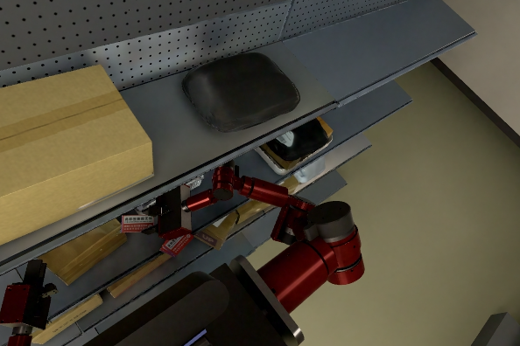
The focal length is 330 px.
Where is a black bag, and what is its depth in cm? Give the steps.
Pixel: (267, 95)
Endpoints: (194, 106), (286, 75)
Size in pixels = sqrt((286 - 194)^2 + (106 - 75)^2) = 97 px
Physical size: about 26.6 cm
Distance = focal length * physical size / size in pixels = 330 * 26.6 / 97 = 90.5 cm
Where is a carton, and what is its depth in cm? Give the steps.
Pixel: (32, 141)
Endpoints: (11, 85), (67, 215)
Size in pixels = sqrt((67 - 11)^2 + (215 - 85)^2) = 142 px
Physical size: about 24.9 cm
Distance = focal length * physical size / size in pixels = 330 * 24.9 / 142 = 57.9 cm
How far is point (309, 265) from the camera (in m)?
0.646
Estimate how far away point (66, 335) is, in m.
1.300
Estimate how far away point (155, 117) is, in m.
0.808
